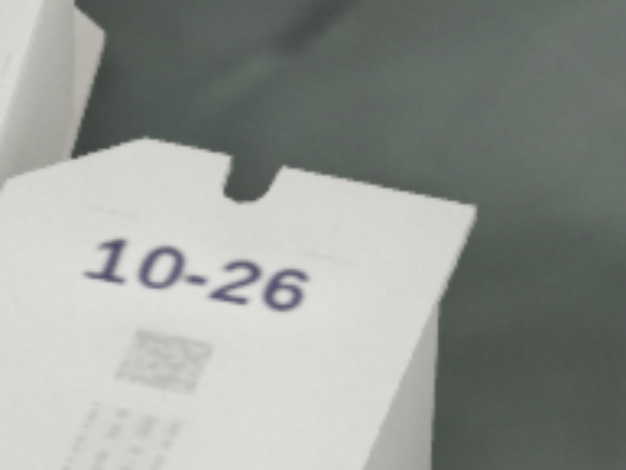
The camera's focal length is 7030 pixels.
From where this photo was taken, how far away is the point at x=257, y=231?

64.8cm

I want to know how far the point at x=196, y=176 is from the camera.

65.4cm

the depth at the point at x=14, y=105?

66.2cm

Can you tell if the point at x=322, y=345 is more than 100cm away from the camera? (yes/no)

No

